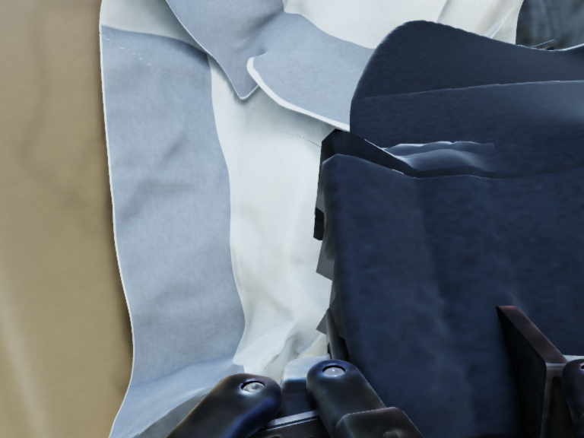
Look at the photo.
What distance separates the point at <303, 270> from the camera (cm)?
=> 36.7 centimeters
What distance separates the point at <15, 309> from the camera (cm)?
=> 33.6 centimeters
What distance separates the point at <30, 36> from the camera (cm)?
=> 34.8 centimeters
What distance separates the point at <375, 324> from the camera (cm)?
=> 13.1 centimeters
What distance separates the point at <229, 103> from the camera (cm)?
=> 42.4 centimeters
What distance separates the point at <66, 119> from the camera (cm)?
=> 36.0 centimeters
